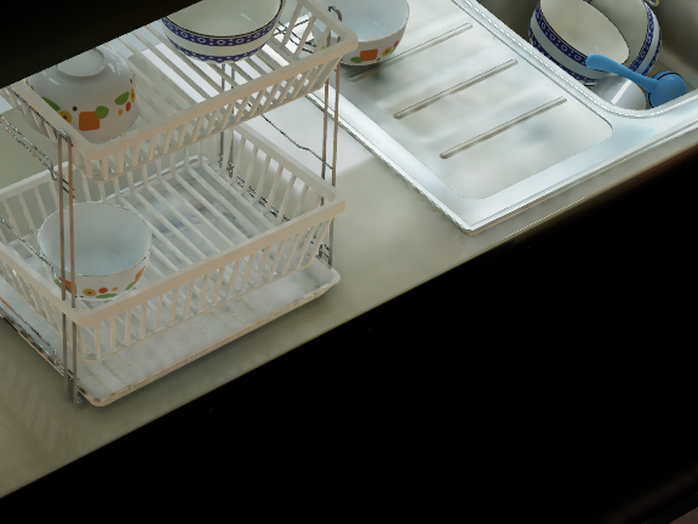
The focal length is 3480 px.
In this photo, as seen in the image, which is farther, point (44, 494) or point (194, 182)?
point (194, 182)

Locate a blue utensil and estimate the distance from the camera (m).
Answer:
(663, 85), 4.994 m

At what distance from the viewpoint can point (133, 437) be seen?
4.283 metres

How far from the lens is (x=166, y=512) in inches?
175.74

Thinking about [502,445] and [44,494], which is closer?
[44,494]

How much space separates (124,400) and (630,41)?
115.0cm

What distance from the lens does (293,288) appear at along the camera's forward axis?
14.668ft

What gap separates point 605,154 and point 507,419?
1.377 feet

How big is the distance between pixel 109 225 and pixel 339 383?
388mm

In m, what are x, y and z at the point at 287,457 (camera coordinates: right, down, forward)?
(-0.080, 0.257, 4.570)

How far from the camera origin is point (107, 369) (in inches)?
171.06

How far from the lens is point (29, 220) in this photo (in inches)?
174.54

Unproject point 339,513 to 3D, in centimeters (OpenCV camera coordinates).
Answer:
(-1.2, 34.2, 472.5)

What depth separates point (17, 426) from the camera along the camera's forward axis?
14.006 feet

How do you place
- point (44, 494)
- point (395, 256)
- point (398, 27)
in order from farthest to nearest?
point (398, 27) > point (395, 256) > point (44, 494)

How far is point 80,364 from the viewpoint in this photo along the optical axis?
434.9 centimetres

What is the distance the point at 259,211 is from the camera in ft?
14.759

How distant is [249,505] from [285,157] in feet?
1.559
